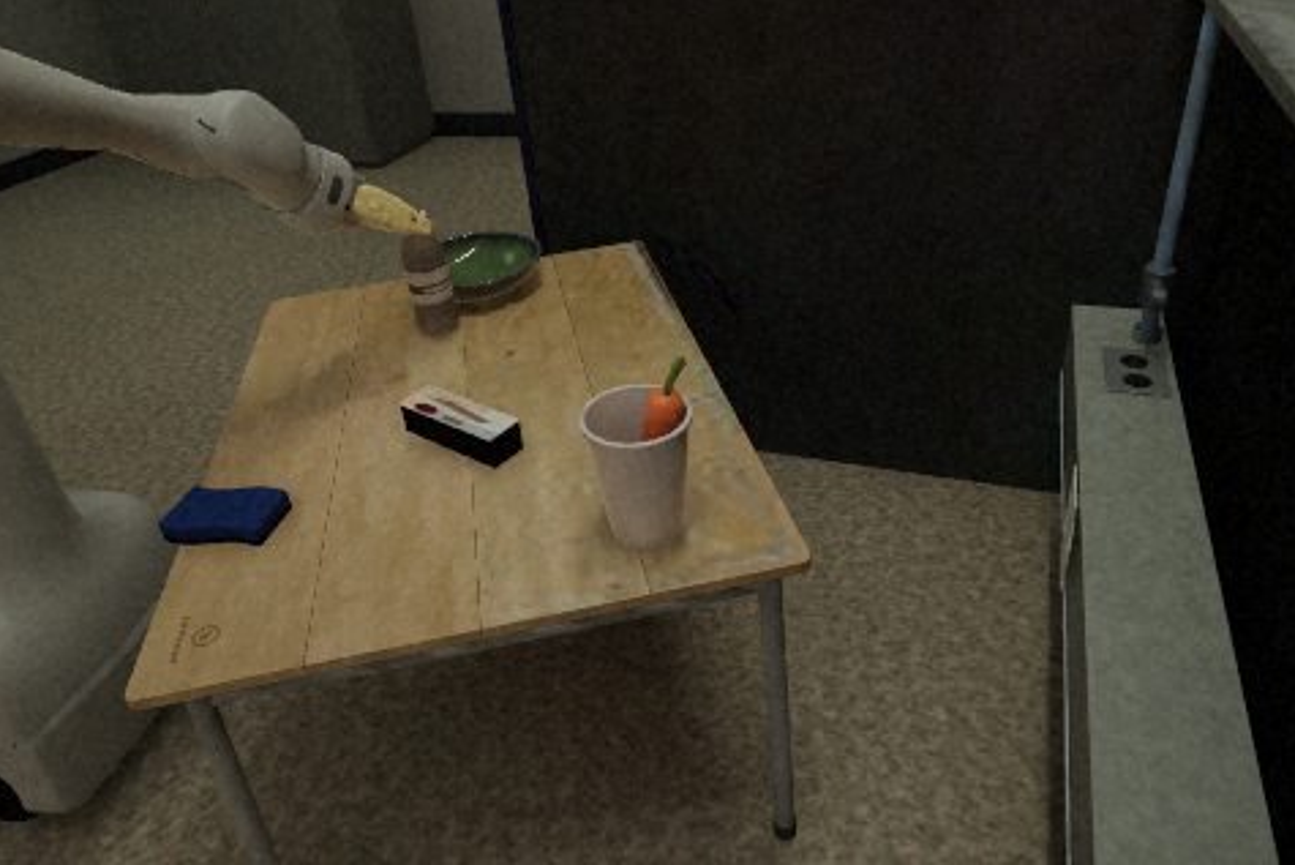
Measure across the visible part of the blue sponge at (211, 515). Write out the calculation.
Actual size ≈ 12.3 cm
Opposite edges: (163, 515), (286, 515)
Apparent size = 286 - 163 = 123 px
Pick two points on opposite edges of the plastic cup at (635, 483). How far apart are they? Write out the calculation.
Actual size ≈ 15.2 cm
Opposite edges: (635, 384), (635, 547)
Apparent size = 547 - 384 = 163 px
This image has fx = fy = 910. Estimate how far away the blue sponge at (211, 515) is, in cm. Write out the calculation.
Distance = focal length * actual size / apparent size = 910 * 12.3 / 123 = 91.0 cm
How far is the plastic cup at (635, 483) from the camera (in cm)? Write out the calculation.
Distance = focal length * actual size / apparent size = 910 * 15.2 / 163 = 84.9 cm
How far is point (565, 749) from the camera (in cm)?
120.3
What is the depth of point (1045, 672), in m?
1.233
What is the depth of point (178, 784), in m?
1.215
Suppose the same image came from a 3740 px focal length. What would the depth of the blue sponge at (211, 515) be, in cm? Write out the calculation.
Distance = focal length * actual size / apparent size = 3740 * 12.3 / 123 = 374.0 cm
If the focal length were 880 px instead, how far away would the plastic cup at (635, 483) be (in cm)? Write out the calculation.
Distance = focal length * actual size / apparent size = 880 * 15.2 / 163 = 82.1 cm
